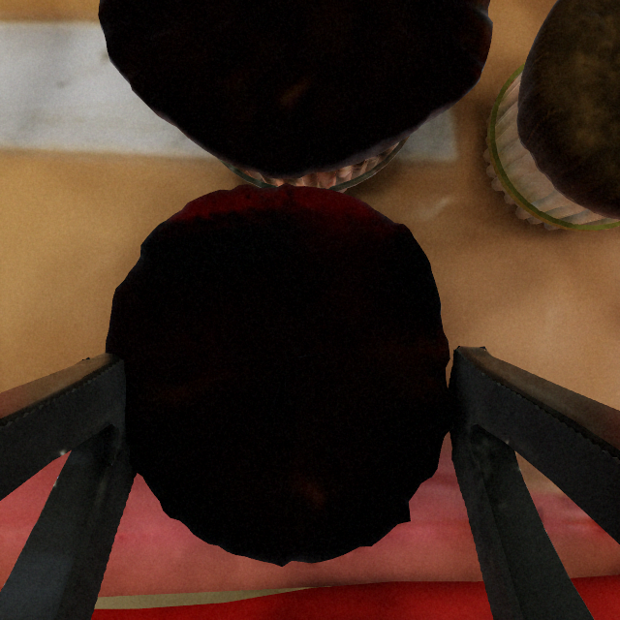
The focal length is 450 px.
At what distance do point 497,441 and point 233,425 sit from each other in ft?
0.135

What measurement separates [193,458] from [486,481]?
0.045m

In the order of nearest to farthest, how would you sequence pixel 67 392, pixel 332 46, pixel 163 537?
pixel 67 392, pixel 332 46, pixel 163 537

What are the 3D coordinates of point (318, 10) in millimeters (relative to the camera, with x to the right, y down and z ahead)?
(1, -51, 78)

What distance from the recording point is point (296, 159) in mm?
77

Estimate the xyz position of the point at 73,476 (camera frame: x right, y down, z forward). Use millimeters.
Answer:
(-36, 25, 68)

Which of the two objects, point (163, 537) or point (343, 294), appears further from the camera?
point (163, 537)

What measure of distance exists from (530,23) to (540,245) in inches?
2.31

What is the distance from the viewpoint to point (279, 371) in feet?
0.237

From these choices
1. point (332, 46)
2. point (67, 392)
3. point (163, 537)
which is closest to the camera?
point (67, 392)

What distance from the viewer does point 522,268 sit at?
0.121m

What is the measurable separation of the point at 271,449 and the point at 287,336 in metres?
0.018

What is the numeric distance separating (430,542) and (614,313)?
76 mm

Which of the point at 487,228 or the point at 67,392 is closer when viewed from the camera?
the point at 67,392

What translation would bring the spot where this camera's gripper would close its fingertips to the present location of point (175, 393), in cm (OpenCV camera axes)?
(-1.9, 0.1, -1.1)

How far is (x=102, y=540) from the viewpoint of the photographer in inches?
2.59

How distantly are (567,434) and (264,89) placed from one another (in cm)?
6.7

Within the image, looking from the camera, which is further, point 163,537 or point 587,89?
point 163,537

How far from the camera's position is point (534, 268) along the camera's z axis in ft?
0.397

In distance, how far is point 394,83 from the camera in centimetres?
7.7

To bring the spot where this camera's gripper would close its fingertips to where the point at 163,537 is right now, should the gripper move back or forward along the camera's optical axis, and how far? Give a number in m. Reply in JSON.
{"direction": "forward", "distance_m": 0.029}

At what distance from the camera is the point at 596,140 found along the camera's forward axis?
80mm

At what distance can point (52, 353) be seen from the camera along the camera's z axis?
0.116 m

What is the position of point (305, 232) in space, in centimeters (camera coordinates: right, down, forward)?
(-0.1, -1.3, 7.5)

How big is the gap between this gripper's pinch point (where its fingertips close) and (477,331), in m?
0.060

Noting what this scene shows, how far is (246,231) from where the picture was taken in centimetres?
7.5

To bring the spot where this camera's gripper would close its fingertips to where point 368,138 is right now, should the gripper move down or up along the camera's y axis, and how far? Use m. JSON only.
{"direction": "up", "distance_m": 0.042}
